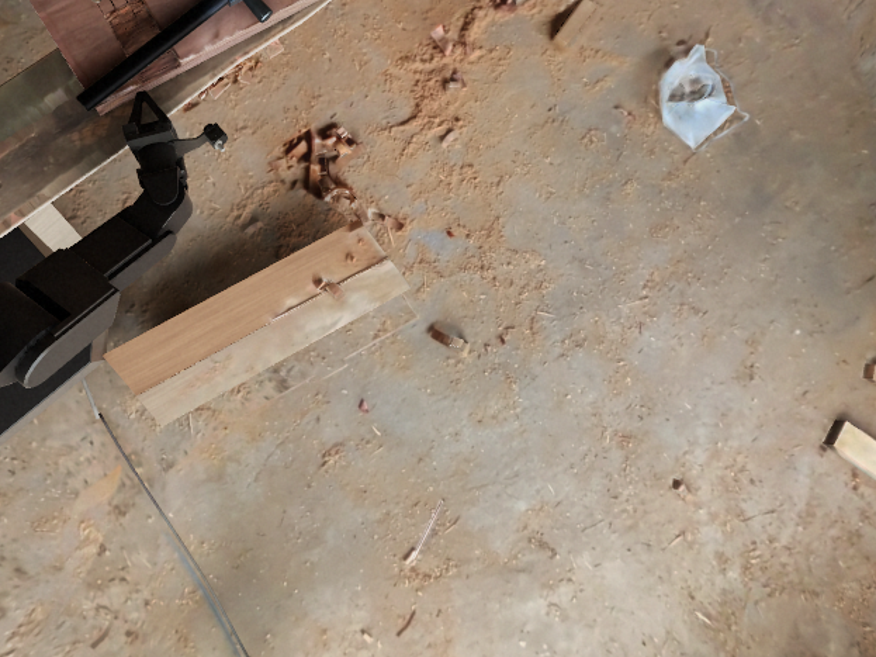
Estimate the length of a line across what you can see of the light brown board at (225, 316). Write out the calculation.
Physical size ≈ 55.8 cm
Endpoints: (119, 375), (372, 237)
Size in pixels = √((372 − 119)² + (375 − 237)²) = 288 px
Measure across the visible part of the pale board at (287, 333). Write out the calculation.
Physical size ≈ 55.8 cm
Endpoints: (149, 411), (399, 272)
Size in pixels = √((399 − 149)² + (411 − 272)²) = 286 px
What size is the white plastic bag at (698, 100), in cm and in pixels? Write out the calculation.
Physical size ≈ 17.7 cm
Endpoints: (669, 68), (720, 125)
Size in pixels = √((720 − 669)² + (125 − 68)²) = 76 px
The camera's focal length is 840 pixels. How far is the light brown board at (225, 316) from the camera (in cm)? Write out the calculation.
Distance from the camera = focal length × physical size / size in pixels = 840 × 55.8 / 288 = 162.8 cm
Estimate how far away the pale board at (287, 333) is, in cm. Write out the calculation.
Distance from the camera = focal length × physical size / size in pixels = 840 × 55.8 / 286 = 163.9 cm
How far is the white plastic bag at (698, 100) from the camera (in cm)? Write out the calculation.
Distance from the camera = focal length × physical size / size in pixels = 840 × 17.7 / 76 = 195.6 cm
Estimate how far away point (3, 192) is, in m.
1.253
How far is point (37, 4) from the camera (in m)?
1.216
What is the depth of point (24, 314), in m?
1.024
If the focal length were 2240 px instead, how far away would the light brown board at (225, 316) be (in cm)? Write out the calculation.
Distance from the camera = focal length × physical size / size in pixels = 2240 × 55.8 / 288 = 434.0 cm
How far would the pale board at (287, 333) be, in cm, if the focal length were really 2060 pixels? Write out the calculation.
Distance from the camera = focal length × physical size / size in pixels = 2060 × 55.8 / 286 = 401.9 cm
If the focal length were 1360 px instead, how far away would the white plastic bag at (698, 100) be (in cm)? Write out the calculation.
Distance from the camera = focal length × physical size / size in pixels = 1360 × 17.7 / 76 = 316.7 cm
